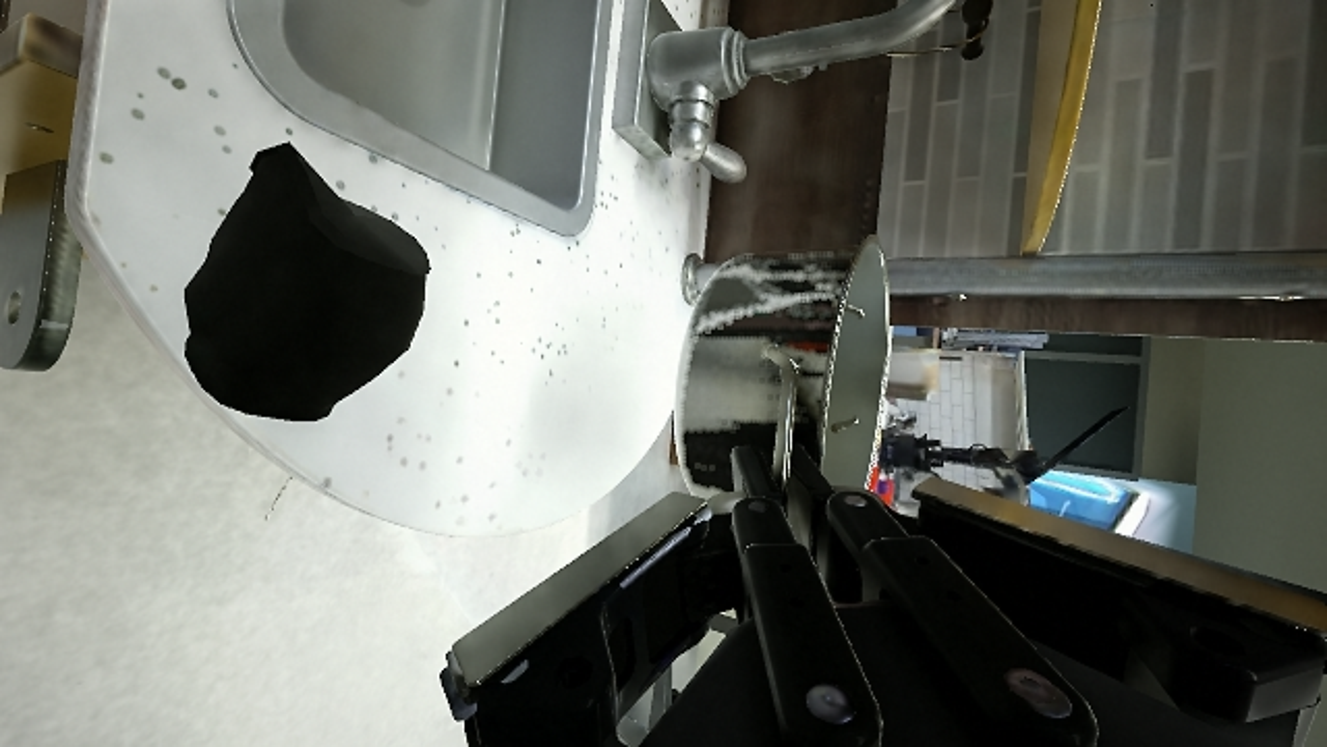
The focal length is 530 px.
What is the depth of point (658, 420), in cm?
42.5
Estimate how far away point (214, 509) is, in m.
0.643
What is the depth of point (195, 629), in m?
0.636
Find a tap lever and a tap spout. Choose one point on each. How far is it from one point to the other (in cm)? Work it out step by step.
Tap lever: pixel (689, 125), depth ~ 33.0 cm
Tap spout: pixel (826, 42), depth ~ 29.6 cm
Offset across the image ~ 8.1 cm
Depth offset = 33.0 - 29.6 = 3.4 cm
Straight-line distance = sqrt(offset across the image**2 + depth offset**2) = sqrt(8.1**2 + 3.4**2) = 8.8 cm
